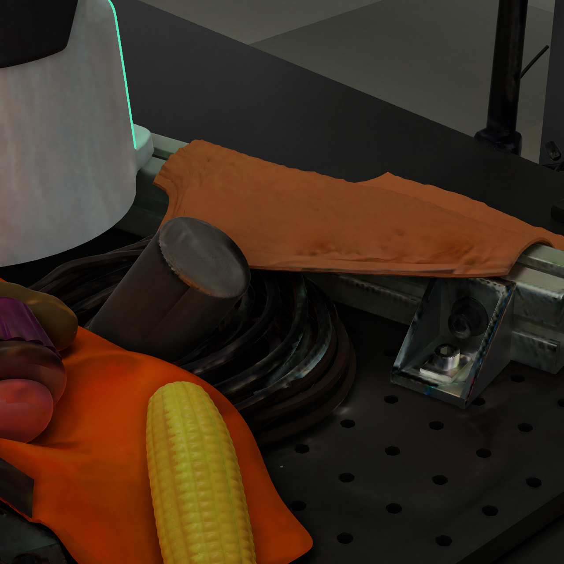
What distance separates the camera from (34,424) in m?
0.518

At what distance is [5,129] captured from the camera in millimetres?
610

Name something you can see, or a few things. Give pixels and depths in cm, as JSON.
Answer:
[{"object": "orange-brown sheet", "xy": [465, 234], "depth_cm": 63.6}, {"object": "yellow food", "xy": [207, 531], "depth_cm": 48.2}]

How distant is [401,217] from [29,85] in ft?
0.563

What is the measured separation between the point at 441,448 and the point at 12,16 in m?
0.245

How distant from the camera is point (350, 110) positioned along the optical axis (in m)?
0.905

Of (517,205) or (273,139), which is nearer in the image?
(517,205)

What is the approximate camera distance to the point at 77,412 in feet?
1.779

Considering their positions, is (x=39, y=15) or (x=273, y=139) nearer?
(x=39, y=15)

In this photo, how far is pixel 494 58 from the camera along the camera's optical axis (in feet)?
2.779

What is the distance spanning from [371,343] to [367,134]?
0.836 ft

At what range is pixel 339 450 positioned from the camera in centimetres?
57.8

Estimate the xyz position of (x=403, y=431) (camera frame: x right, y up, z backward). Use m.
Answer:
(0.049, -0.060, -0.589)

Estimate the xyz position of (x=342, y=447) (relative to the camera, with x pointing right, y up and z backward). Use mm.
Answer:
(24, -66, -580)

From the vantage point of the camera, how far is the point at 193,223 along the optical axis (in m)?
0.593

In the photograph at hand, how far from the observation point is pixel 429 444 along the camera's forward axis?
58.1cm

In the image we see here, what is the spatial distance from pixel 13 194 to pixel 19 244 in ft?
0.072

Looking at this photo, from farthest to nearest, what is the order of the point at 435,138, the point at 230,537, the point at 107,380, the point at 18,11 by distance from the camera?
the point at 435,138 > the point at 18,11 > the point at 107,380 > the point at 230,537
